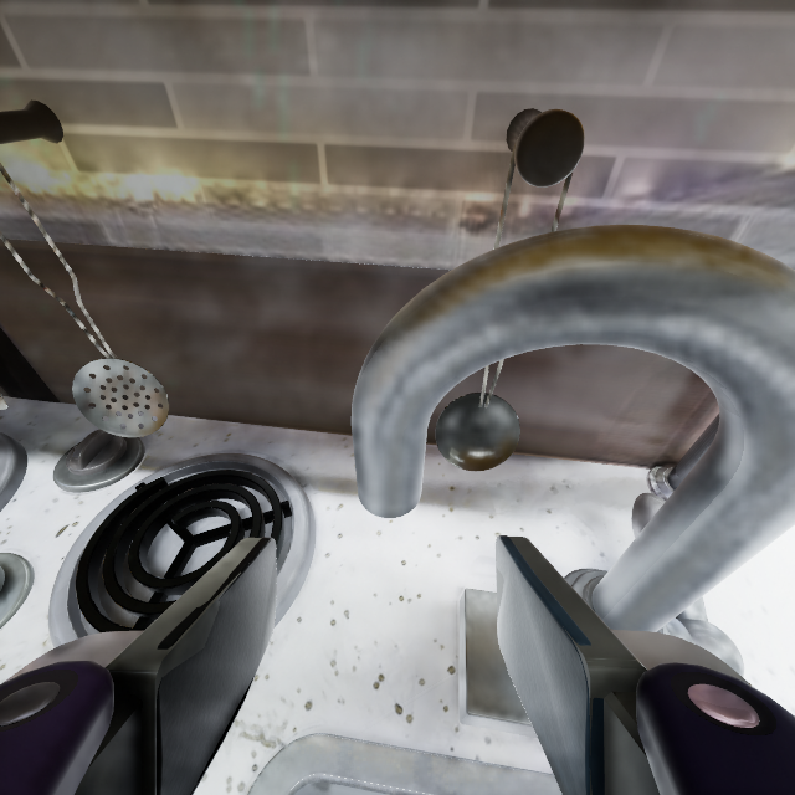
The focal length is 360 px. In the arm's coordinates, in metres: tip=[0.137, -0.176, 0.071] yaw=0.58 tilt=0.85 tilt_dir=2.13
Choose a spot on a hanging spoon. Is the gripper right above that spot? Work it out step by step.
Hanging spoon: at (491, 436)
Spot straight below the gripper: (384, 700)
Gap right in the picture ≈ 0.052 m
Gap up in the picture ≈ 0.093 m
Picture right, in the arm's axes = (cos(yaw), sin(yaw)) = (cos(0.58), sin(0.58)) = (0.836, 0.548)
Picture up, in the arm's axes = (-sin(yaw), cos(yaw)) = (-0.548, 0.836)
Move = gap right · picture right + gap up · picture up = 0.052 · (0.836, 0.548) + 0.093 · (-0.548, 0.836) = (-0.007, 0.106) m
New position = tip + move = (0.137, -0.176) + (-0.007, 0.106) = (0.130, -0.070) m
Distance to move = √((-0.007)² + 0.106²) = 0.106 m
Lined up (within 0.02 m)? 0.106 ≥ 0.02, so no
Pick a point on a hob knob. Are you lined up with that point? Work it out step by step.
Hob knob: at (87, 455)
Spot straight below the gripper: (384, 700)
Gap right in the picture ≈ -0.202 m
Gap up in the picture ≈ 0.124 m
Picture right, in the arm's axes = (cos(yaw), sin(yaw)) = (cos(0.58), sin(0.58)) = (0.836, 0.548)
Picture up, in the arm's axes = (-sin(yaw), cos(yaw)) = (-0.548, 0.836)
Move = gap right · picture right + gap up · picture up = -0.202 · (0.836, 0.548) + 0.124 · (-0.548, 0.836) = (-0.237, -0.007) m
New position = tip + move = (0.137, -0.176) + (-0.237, -0.007) = (-0.100, -0.183) m
Distance to move = √((-0.237)² + (-0.007)²) = 0.237 m
Lined up (within 0.02 m)? 0.237 ≥ 0.02, so no
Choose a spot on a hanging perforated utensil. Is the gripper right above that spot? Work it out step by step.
Hanging perforated utensil: at (93, 395)
Spot straight below the gripper: (384, 700)
Gap right in the picture ≈ -0.160 m
Gap up in the picture ≈ 0.114 m
Picture right, in the arm's axes = (cos(yaw), sin(yaw)) = (cos(0.58), sin(0.58)) = (0.836, 0.548)
Picture up, in the arm's axes = (-sin(yaw), cos(yaw)) = (-0.548, 0.836)
Move = gap right · picture right + gap up · picture up = -0.160 · (0.836, 0.548) + 0.114 · (-0.548, 0.836) = (-0.196, 0.008) m
New position = tip + move = (0.137, -0.176) + (-0.196, 0.008) = (-0.059, -0.168) m
Distance to move = √((-0.196)² + 0.008²) = 0.196 m
Lined up (within 0.02 m)? 0.196 ≥ 0.02, so no
